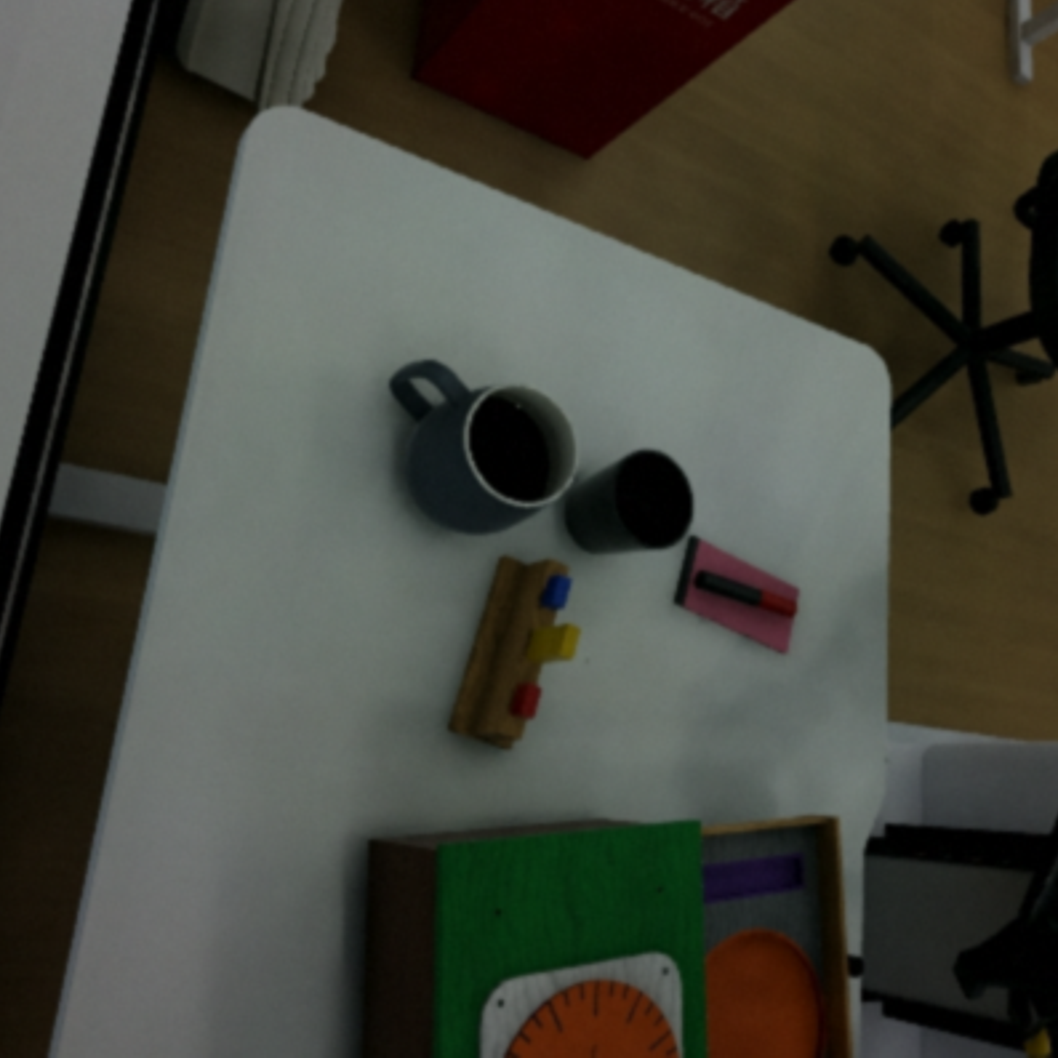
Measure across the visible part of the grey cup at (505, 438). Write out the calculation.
True size ≈ 10.7 cm
Opposite edges: (405, 455), (572, 427)
Size in pixels = √((572 − 405)² + (455 − 427)²) = 169 px
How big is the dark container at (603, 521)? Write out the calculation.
True size ≈ 9.0 cm
Opposite edges: (564, 502), (692, 502)
Size in pixels = 692 − 564 = 128 px
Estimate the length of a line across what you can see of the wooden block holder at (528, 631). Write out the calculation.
True size ≈ 12.4 cm
Opposite edges: (493, 745), (551, 559)
Size in pixels = √((551 − 493)² + (745 − 559)²) = 195 px
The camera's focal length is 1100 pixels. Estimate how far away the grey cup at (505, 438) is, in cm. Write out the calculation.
Depth = focal length × true size ÷ size in pixels = 1100 × 10.7 ÷ 169 = 69.6 cm
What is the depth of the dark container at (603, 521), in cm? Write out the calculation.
Depth = focal length × true size ÷ size in pixels = 1100 × 9.0 ÷ 128 = 77.3 cm
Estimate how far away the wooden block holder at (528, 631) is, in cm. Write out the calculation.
Depth = focal length × true size ÷ size in pixels = 1100 × 12.4 ÷ 195 = 69.9 cm
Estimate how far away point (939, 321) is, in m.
2.153
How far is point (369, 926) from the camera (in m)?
0.643
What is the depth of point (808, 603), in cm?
91.6
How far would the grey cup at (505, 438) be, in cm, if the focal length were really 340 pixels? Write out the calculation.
Depth = focal length × true size ÷ size in pixels = 340 × 10.7 ÷ 169 = 21.5 cm
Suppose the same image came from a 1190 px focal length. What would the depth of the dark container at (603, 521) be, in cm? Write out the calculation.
Depth = focal length × true size ÷ size in pixels = 1190 × 9.0 ÷ 128 = 83.7 cm
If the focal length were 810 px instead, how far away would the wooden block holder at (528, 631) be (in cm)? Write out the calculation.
Depth = focal length × true size ÷ size in pixels = 810 × 12.4 ÷ 195 = 51.5 cm
